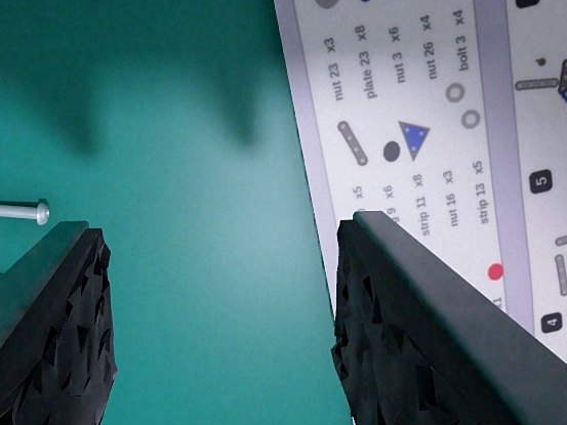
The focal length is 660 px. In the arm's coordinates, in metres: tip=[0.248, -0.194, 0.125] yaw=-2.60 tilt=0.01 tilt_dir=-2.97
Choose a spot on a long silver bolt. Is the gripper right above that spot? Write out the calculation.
Long silver bolt: at (30, 211)
Where the gripper would land: (216, 183)
Gap right in the picture ≈ -0.046 m
Gap up in the picture ≈ -0.005 m
Picture right, in the arm's axes = (cos(yaw), sin(yaw)) = (cos(-2.60), sin(-2.60)) = (-0.857, -0.516)
Picture up, in the arm's axes = (-sin(yaw), cos(yaw)) = (0.516, -0.857)
Move = gap right * picture right + gap up * picture up = -0.046 * (-0.857, -0.516) + (-0.005) * (0.516, -0.857) = (0.037, 0.028) m
Target = tip + move = (0.248, -0.194) + (0.037, 0.028) = (0.285, -0.166) m
Length of the move = sqrt(0.037^2 + 0.028^2) = 0.046 m
Lined up (within 0.02 m)? 0.046 >= 0.02, so no
